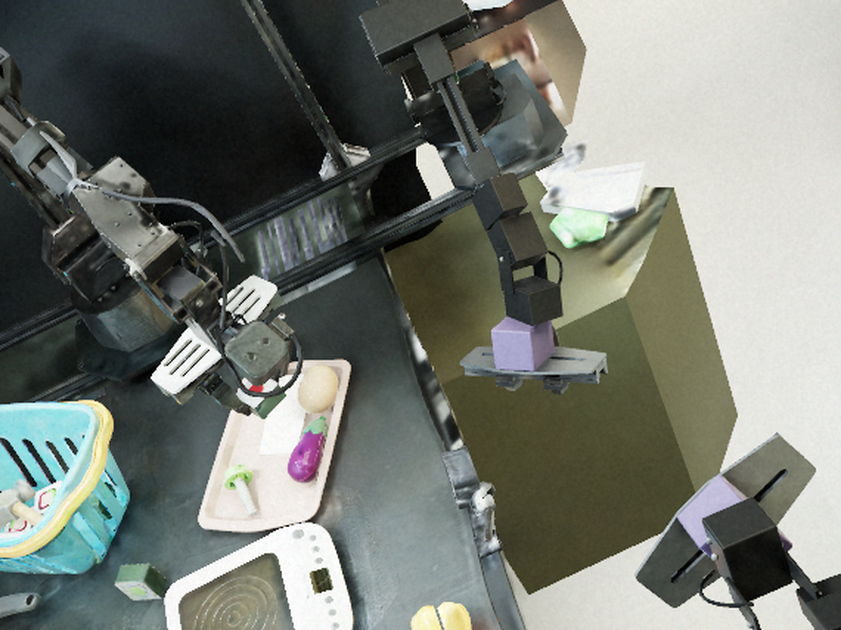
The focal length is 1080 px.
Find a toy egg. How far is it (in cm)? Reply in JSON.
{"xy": [319, 387], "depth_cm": 120.3}
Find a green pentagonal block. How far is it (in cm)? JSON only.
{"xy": [580, 225], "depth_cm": 153.3}
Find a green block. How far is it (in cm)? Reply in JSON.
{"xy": [133, 582], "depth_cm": 112.1}
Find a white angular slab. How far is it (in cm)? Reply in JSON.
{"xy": [593, 186], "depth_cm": 158.2}
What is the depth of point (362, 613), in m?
1.038
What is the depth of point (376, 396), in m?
1.221
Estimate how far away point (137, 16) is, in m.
1.319
